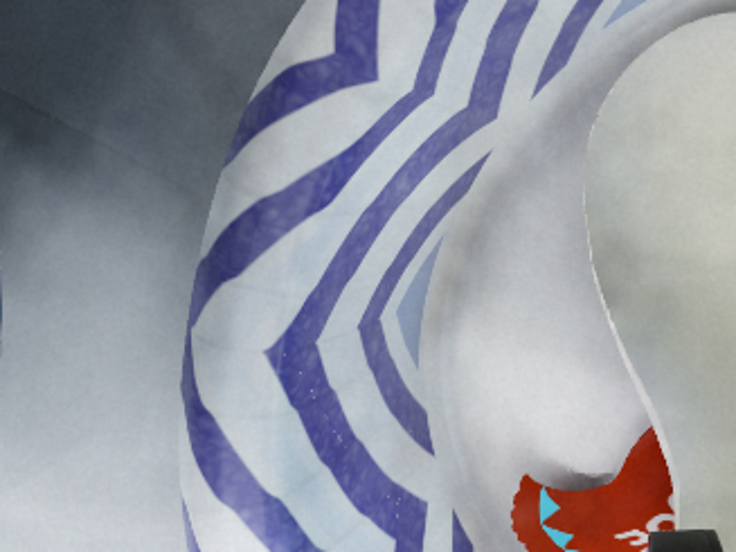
Quick one: depth of pixel x=665, y=239? (in cm) Round it. Format: JSON
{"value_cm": 19}
Not the pixel distance, the real one: how far is pixel x=566, y=519 from pixel x=642, y=156? (in cm) Round it. Format: JSON
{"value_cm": 5}
Which is closer: pixel x=217, y=415, pixel x=588, y=100? Format: JSON
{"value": "pixel x=217, y=415"}
What's the 3D distance pixel x=217, y=415 to pixel x=665, y=239? (in cm) Round it. Format: JSON
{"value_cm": 6}
From this vantage point, how far off is pixel x=575, y=109? (in cm) Round it. Format: JSON
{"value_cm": 19}
Depth estimate for pixel x=712, y=303, please. (in cm) Round it. Format: JSON
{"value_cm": 19}
